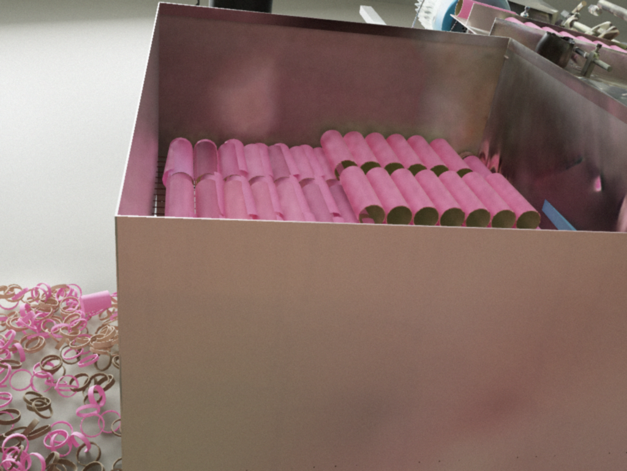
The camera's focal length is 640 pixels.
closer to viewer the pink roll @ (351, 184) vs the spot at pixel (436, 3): The pink roll @ (351, 184).
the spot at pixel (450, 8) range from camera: 2.0 metres.
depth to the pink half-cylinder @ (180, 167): 1.3 metres.
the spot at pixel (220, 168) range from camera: 1.4 metres.
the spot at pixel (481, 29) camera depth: 1.8 metres.
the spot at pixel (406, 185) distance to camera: 1.3 metres.
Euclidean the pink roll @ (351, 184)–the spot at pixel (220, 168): 0.3 metres.
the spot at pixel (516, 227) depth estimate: 1.3 metres.
